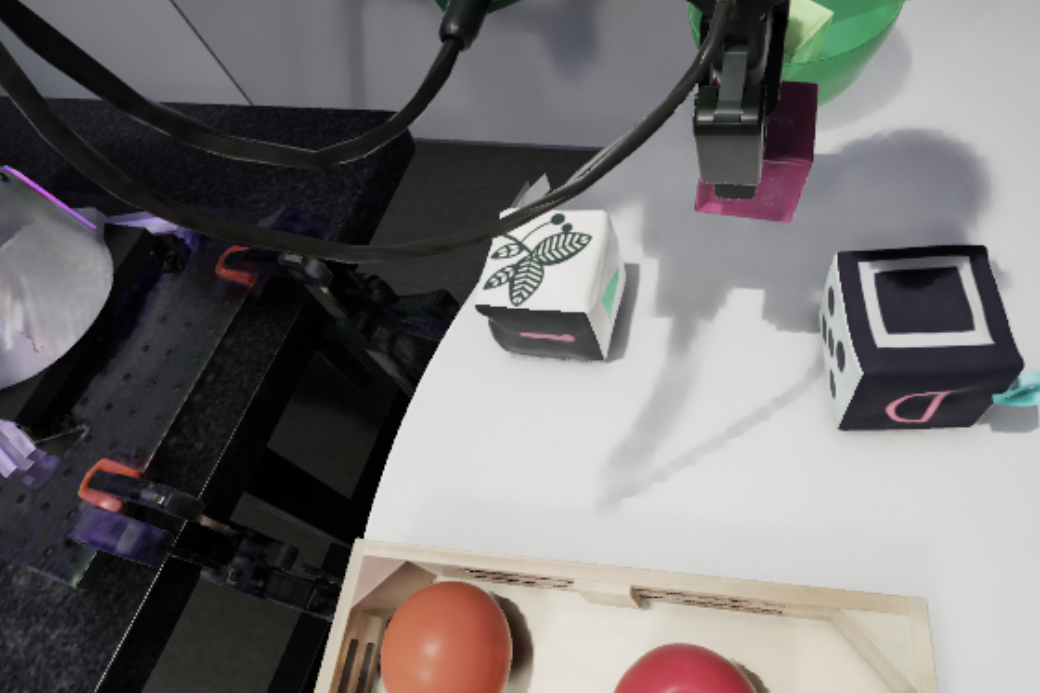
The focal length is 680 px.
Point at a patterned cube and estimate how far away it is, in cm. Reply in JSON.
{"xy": [920, 344], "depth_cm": 34.6}
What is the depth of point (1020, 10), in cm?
54.8
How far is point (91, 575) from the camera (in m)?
0.442
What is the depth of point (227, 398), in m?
0.499
